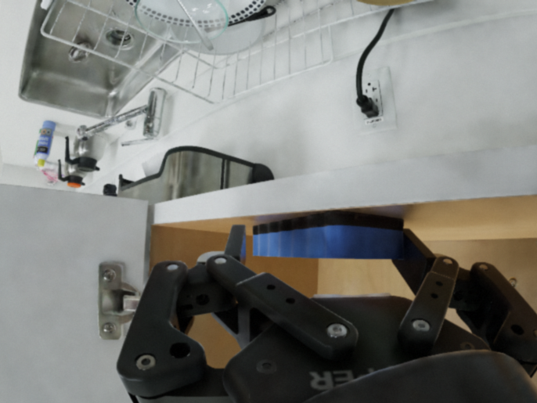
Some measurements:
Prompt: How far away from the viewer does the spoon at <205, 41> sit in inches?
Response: Its depth is about 16.9 inches.

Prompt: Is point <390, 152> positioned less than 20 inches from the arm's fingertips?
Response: yes

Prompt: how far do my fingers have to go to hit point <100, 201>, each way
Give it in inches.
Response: That's 6.7 inches left, 0.1 inches up and 2.1 inches forward.

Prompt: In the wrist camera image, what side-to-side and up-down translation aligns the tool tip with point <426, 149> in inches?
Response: That's 7.8 inches right and 1.0 inches up.

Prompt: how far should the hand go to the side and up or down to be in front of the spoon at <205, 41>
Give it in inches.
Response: Translate 5.4 inches left and 7.5 inches up.

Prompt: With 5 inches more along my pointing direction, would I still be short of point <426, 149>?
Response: yes

